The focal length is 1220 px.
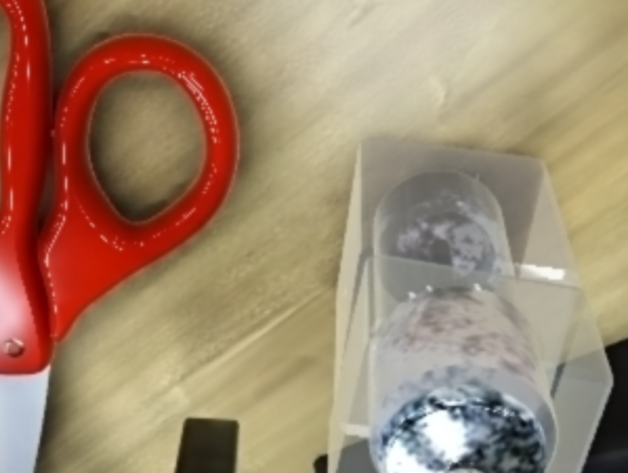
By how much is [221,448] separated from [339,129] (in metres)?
0.115

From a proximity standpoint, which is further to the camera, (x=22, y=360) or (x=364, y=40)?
(x=22, y=360)

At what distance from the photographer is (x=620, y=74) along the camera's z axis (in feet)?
0.809

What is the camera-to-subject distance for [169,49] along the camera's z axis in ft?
0.783

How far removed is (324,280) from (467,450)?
0.288 ft

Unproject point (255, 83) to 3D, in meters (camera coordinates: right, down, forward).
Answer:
(-0.012, -0.031, 0.250)

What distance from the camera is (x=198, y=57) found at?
24.2 cm

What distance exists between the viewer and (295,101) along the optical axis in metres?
0.252

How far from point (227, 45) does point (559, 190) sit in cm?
7.7

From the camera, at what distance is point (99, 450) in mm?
298

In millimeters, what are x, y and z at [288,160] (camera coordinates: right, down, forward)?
(-5, -16, 258)

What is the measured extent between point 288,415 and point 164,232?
0.061m

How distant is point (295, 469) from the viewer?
0.299m

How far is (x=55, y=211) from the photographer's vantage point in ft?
0.838

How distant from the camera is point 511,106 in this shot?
251 millimetres
